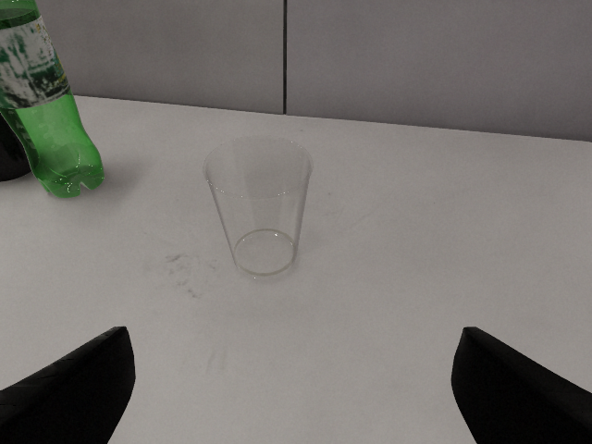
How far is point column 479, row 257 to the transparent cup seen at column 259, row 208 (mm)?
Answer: 204 millimeters or so.
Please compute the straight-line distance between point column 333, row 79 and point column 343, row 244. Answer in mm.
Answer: I get 237 millimeters.
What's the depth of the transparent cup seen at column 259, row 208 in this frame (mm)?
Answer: I'd estimate 238 millimeters.
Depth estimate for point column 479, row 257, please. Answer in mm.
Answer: Somewhere near 322 millimeters.
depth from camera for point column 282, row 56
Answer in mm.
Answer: It's about 453 millimeters away.
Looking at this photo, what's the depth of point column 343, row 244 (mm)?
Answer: The depth is 332 millimeters.
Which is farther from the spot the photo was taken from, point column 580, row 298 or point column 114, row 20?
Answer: Point column 114, row 20 is further.
